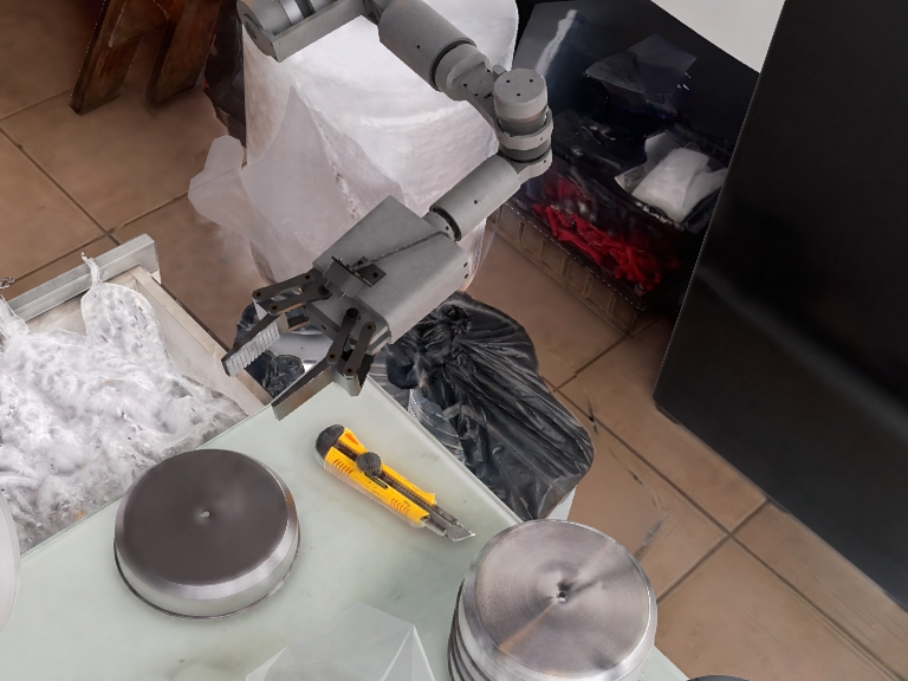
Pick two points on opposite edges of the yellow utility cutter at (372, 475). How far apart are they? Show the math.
True span: about 16.2 cm
Endpoints: (318, 435), (458, 540)
Span in pixels = sqrt((458 - 318)^2 + (540 - 435)^2) = 175 px
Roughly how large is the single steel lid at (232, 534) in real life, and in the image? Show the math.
True span: about 15.0 cm
Endpoints: (114, 534), (300, 534)
Span in pixels = 300 - 114 = 186 px
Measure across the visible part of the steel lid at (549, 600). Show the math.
True span: about 15.2 cm
Endpoints: (456, 600), (656, 600)
Span in pixels = 656 - 456 = 200 px
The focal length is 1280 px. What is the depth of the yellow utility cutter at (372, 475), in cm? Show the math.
Distance = focal length * true span / span in pixels = 1280 * 16.2 / 175 = 118.5 cm
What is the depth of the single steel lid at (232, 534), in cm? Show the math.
Distance = focal length * true span / span in pixels = 1280 * 15.0 / 186 = 103.2 cm
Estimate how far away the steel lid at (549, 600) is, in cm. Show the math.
Distance = focal length * true span / span in pixels = 1280 * 15.2 / 200 = 97.3 cm
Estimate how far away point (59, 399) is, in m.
1.199
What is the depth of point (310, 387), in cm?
104.0
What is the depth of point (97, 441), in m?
1.176
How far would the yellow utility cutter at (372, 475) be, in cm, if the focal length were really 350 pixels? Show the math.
Distance = focal length * true span / span in pixels = 350 * 16.2 / 175 = 32.4 cm
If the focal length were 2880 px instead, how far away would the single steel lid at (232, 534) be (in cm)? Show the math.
Distance = focal length * true span / span in pixels = 2880 * 15.0 / 186 = 232.3 cm
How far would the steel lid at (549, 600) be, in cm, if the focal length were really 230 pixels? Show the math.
Distance = focal length * true span / span in pixels = 230 * 15.2 / 200 = 17.5 cm
